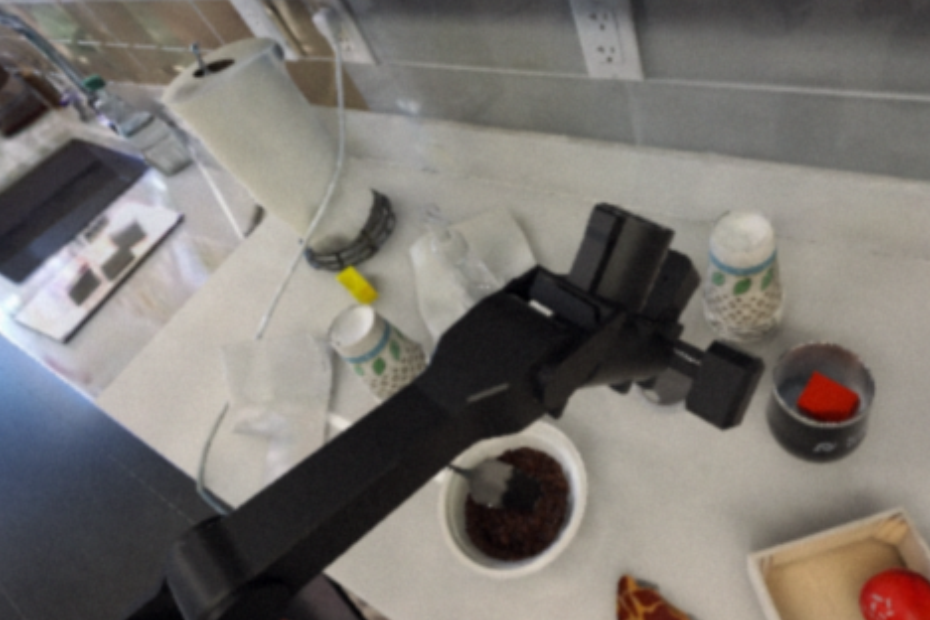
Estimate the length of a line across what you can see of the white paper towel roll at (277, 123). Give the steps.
Actual span ≈ 14.6 cm
Opposite edges: (226, 170), (305, 98)
Apparent span = √((305 − 226)² + (170 − 98)²) = 107 px
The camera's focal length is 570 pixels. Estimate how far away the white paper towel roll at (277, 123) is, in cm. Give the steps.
Distance = focal length × actual span ÷ apparent span = 570 × 14.6 ÷ 107 = 77.8 cm
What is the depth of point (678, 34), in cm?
58.6
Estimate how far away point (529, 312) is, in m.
0.34
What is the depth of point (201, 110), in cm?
68.3
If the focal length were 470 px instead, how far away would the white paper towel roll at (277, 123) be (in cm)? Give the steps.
Distance = focal length × actual span ÷ apparent span = 470 × 14.6 ÷ 107 = 64.1 cm
